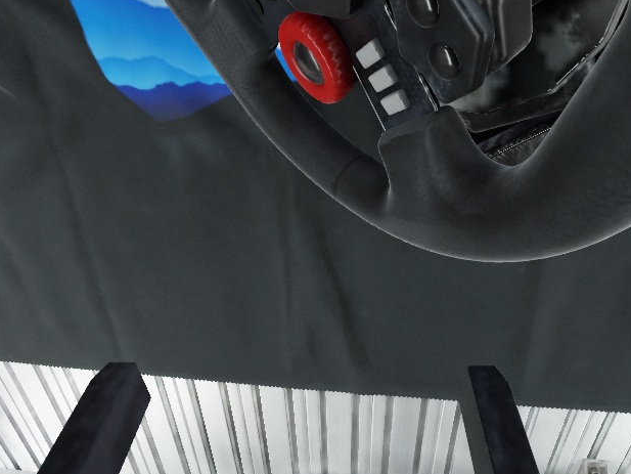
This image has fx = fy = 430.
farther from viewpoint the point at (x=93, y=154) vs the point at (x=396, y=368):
the point at (x=396, y=368)
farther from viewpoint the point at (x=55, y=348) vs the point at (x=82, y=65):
the point at (x=55, y=348)
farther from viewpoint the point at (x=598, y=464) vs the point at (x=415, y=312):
the point at (x=598, y=464)
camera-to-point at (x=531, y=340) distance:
0.403 m
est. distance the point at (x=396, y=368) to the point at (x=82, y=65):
0.401 m
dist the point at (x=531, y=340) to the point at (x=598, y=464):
0.220 m
